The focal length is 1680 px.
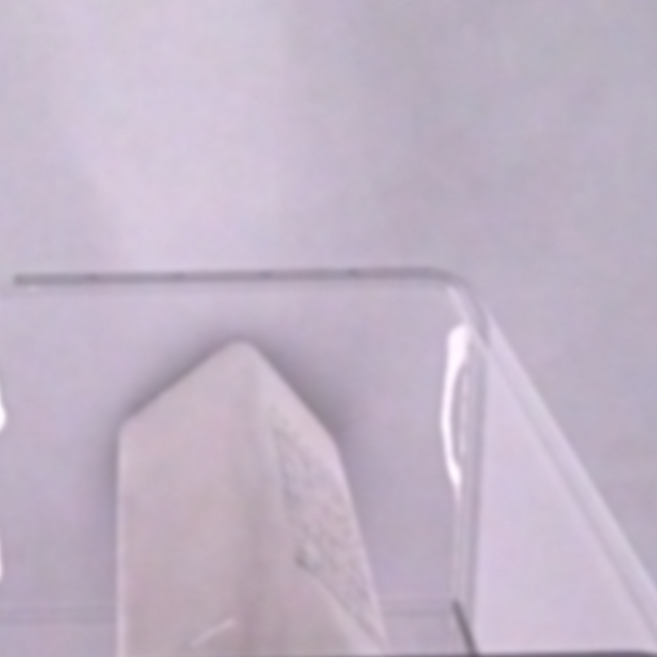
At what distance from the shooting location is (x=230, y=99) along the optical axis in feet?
0.605

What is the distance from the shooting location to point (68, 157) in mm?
185

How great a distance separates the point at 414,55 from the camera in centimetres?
18.5

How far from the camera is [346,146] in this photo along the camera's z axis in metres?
0.188

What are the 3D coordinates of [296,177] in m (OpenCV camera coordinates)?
(-0.004, -0.017, 0.188)

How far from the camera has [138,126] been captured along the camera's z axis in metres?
0.184

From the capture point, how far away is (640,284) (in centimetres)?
19.7

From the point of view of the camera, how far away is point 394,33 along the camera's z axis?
0.184m

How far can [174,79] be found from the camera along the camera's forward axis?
0.600 ft

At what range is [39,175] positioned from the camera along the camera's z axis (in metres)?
0.185

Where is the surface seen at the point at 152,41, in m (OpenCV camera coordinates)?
(-0.019, -0.031, 0.181)

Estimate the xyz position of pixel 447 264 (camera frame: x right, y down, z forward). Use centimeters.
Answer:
(1.3, -0.7, 19.4)
